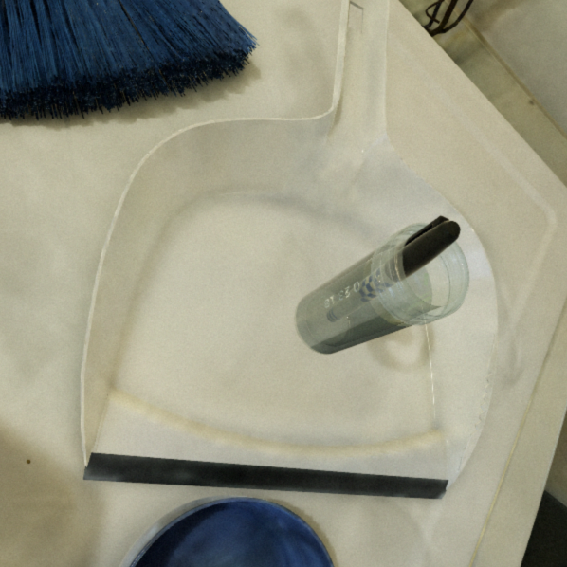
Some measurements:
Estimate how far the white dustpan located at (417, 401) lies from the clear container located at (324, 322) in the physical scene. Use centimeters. Around 10.6 cm, point to point.
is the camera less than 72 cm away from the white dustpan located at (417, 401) yes
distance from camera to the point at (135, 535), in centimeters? About 21.5 cm.
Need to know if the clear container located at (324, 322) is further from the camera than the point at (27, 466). yes
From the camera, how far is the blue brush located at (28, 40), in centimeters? Roughly 25.0 cm.
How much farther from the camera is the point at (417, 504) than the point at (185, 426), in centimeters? The point at (417, 504) is farther by 5.0 cm.
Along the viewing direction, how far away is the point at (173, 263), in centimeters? About 26.9 cm from the camera.
